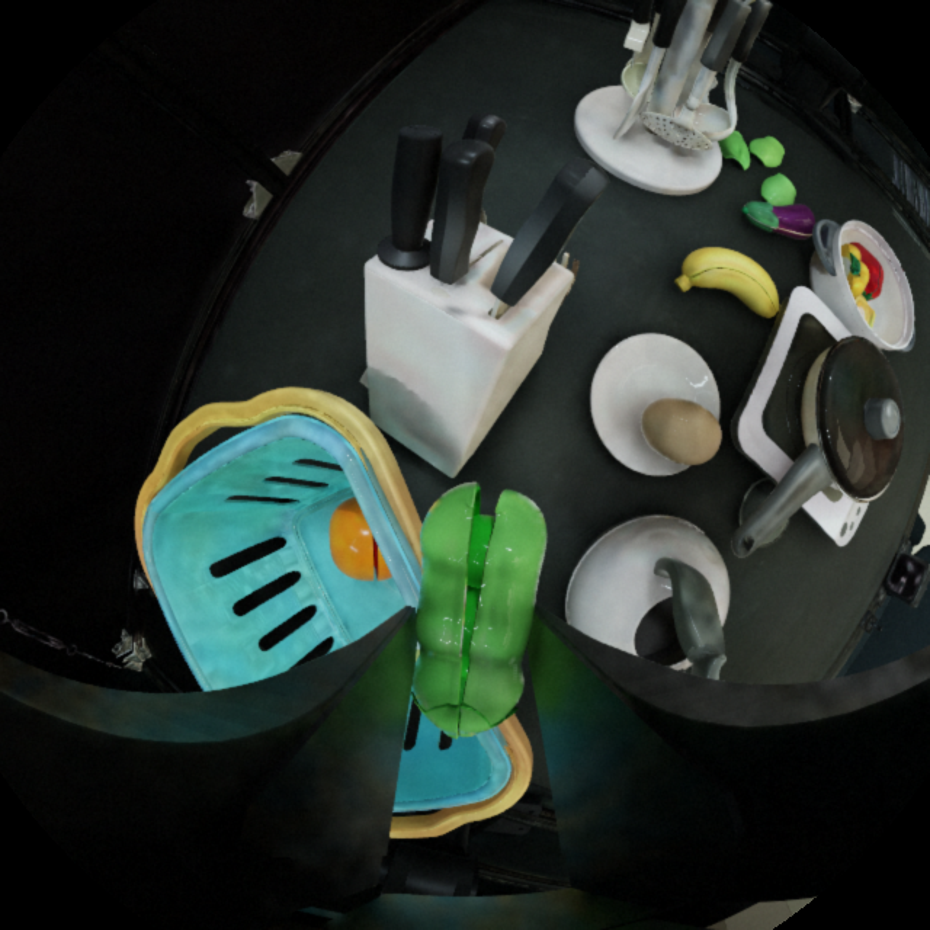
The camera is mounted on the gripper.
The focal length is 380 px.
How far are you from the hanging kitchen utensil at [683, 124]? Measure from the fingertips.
The straight-line distance between the gripper tips and the hanging kitchen utensil at [683, 124] is 322 mm.
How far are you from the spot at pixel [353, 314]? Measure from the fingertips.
The straight-line distance between the gripper tips and the spot at pixel [353, 314] is 251 mm.
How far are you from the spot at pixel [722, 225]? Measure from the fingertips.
The straight-line distance between the gripper tips and the spot at pixel [722, 225] is 349 mm.
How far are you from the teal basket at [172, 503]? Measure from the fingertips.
The straight-line distance between the gripper tips and the teal basket at [172, 503] is 181 mm.
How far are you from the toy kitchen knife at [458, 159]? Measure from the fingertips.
The straight-line distance between the gripper tips and the toy kitchen knife at [458, 159] is 138 mm.
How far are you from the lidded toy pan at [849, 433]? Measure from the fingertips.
The straight-line distance between the gripper tips and the lidded toy pan at [849, 433] is 262 mm.
